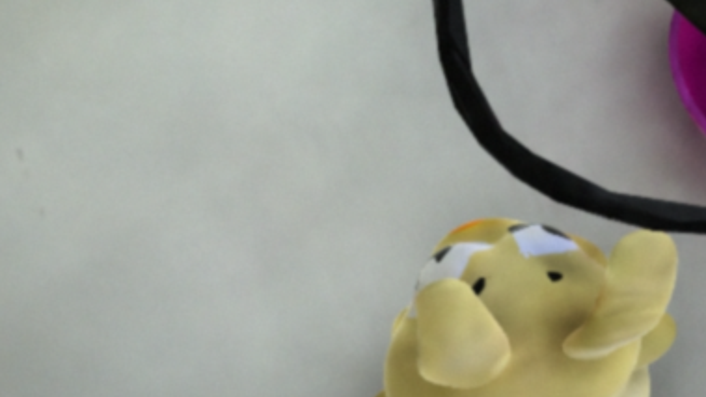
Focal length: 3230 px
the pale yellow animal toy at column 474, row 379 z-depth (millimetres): 697
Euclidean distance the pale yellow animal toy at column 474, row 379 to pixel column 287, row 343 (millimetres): 115
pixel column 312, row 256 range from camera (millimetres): 807
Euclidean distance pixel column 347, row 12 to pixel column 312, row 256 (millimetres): 63
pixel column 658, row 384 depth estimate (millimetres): 797
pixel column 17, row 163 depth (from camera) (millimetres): 815
